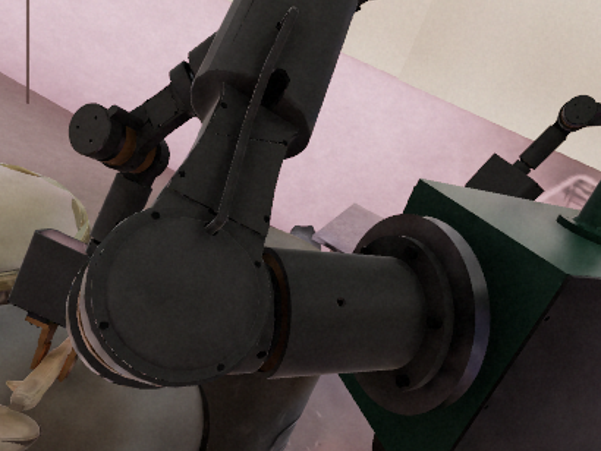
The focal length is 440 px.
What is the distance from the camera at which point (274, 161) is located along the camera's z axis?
0.24m

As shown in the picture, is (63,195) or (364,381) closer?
(364,381)

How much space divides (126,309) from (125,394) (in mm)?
476

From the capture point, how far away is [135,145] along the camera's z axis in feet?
1.53

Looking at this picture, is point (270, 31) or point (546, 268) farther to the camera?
point (546, 268)

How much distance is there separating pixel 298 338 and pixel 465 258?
0.439 ft

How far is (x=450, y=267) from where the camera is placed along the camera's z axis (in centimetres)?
31.9

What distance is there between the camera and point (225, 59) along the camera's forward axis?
9.48 inches

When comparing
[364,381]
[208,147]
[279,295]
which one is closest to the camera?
[208,147]

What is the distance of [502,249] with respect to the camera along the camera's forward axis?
33.0 centimetres

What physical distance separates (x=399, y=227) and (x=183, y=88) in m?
0.24

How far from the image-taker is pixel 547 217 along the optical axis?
43.7 centimetres

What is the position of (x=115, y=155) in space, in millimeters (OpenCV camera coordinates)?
(-183, -66, 449)

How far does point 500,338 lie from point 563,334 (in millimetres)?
45

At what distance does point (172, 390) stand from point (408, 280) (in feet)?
1.44

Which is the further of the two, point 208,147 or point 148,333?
point 208,147

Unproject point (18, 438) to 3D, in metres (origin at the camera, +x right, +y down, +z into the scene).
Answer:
(-0.261, 0.199, 0.391)

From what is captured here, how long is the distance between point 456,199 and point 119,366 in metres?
0.30

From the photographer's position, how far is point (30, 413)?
51.6 cm

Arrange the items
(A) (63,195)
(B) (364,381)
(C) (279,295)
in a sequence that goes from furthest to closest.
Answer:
(A) (63,195) → (B) (364,381) → (C) (279,295)

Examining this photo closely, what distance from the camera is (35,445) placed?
0.49m

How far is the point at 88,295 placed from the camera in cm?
18.0

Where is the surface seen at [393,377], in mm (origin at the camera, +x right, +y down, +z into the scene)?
(76, 124, 345)
